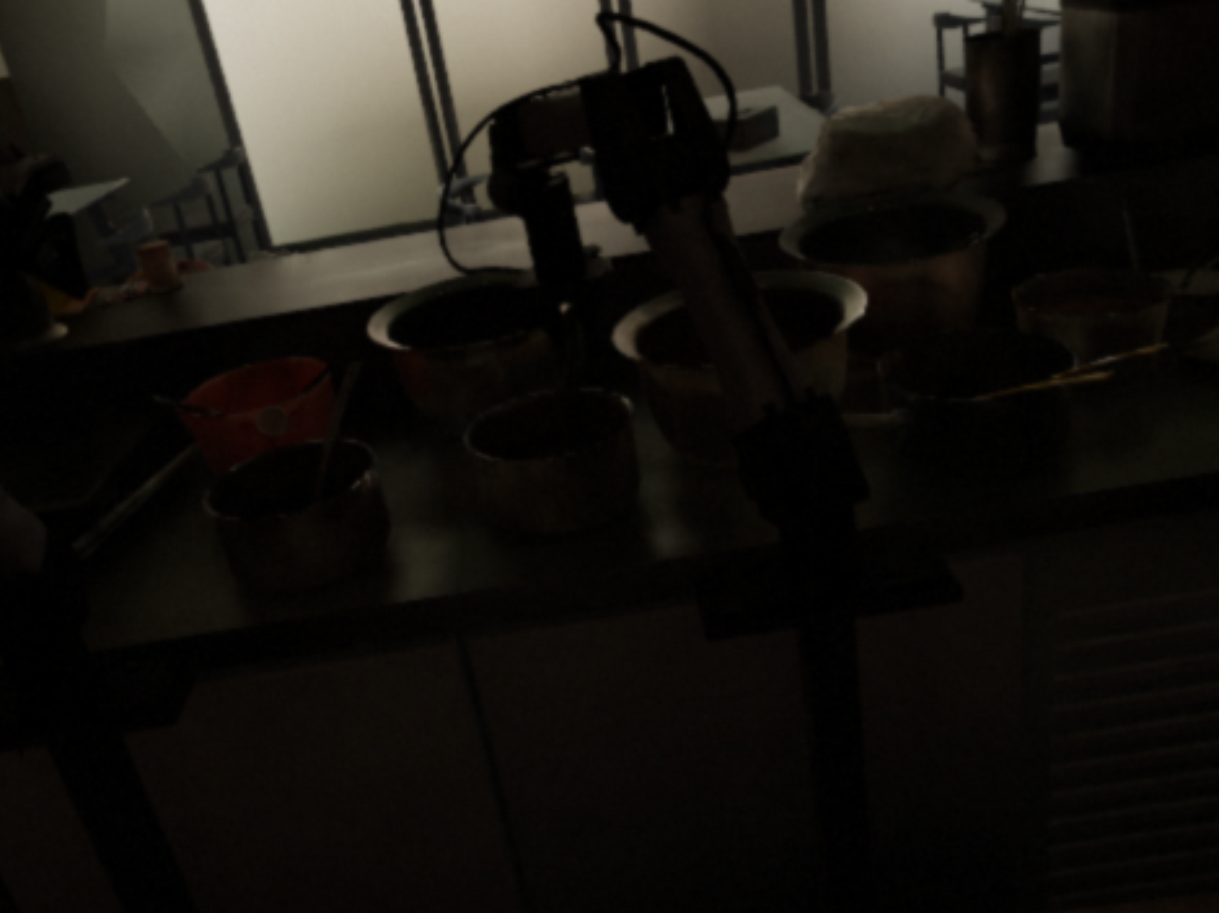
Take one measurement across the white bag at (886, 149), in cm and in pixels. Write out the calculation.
Actual size ≈ 22.8 cm
Opposite edges: (802, 163), (975, 135)
Size in the image = √((975 - 802)² + (163 - 135)²) = 175 px
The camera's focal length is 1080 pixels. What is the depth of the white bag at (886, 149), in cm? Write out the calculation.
Depth = focal length × actual size / size in the image = 1080 × 22.8 / 175 = 140.7 cm
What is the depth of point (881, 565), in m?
0.905
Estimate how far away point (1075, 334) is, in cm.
112.8
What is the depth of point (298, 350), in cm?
154.6
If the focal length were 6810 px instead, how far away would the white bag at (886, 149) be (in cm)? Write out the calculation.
Depth = focal length × actual size / size in the image = 6810 × 22.8 / 175 = 887.2 cm
